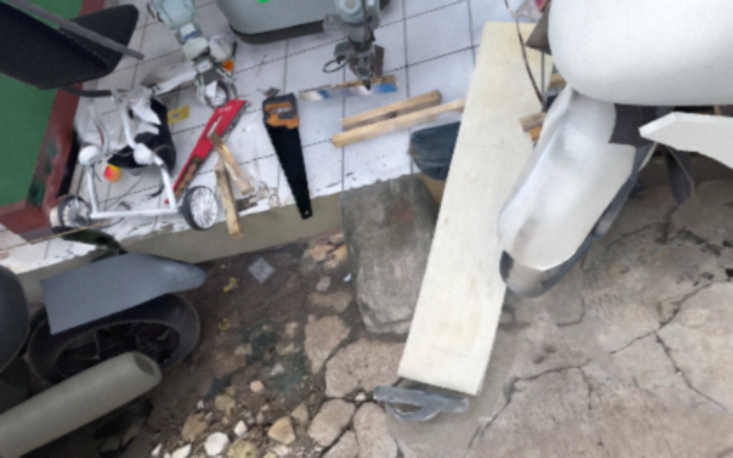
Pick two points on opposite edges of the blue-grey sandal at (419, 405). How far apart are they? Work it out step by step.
True size ≈ 6.8 cm
Edges: (418, 420), (422, 390)
Size in the image = √((422 − 418)² + (420 − 390)²) = 30 px
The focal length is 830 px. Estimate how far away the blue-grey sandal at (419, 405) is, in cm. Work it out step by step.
Distance from the camera = focal length × true size ÷ size in the image = 830 × 6.8 ÷ 30 = 188.1 cm
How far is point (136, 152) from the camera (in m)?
2.297
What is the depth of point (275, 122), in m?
2.462
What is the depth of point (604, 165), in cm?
160.4
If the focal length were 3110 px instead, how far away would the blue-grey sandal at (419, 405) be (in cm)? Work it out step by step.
Distance from the camera = focal length × true size ÷ size in the image = 3110 × 6.8 ÷ 30 = 704.9 cm
